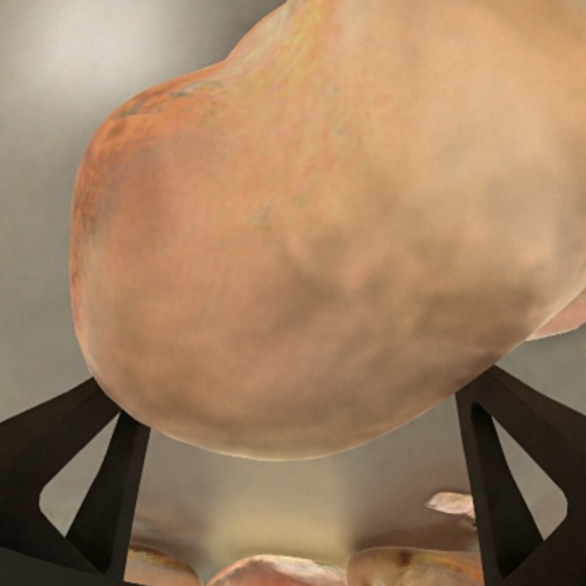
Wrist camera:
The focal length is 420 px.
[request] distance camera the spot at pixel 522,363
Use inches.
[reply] 7.6 in
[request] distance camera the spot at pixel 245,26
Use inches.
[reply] 4.7 in
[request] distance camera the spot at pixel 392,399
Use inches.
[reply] 3.2 in
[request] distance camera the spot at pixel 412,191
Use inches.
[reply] 2.2 in
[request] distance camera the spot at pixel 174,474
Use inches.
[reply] 9.7 in
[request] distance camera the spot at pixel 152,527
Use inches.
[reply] 11.5 in
